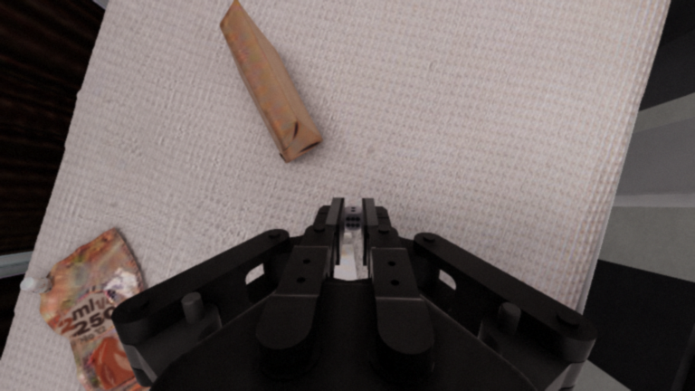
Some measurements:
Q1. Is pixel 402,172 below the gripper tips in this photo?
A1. no

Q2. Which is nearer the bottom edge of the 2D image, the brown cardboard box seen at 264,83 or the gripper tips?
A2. the gripper tips

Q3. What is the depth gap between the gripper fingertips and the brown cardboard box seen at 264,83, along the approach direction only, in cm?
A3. ~9.7 cm

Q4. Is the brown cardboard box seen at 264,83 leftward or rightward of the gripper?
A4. left

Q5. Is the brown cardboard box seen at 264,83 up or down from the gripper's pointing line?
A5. up

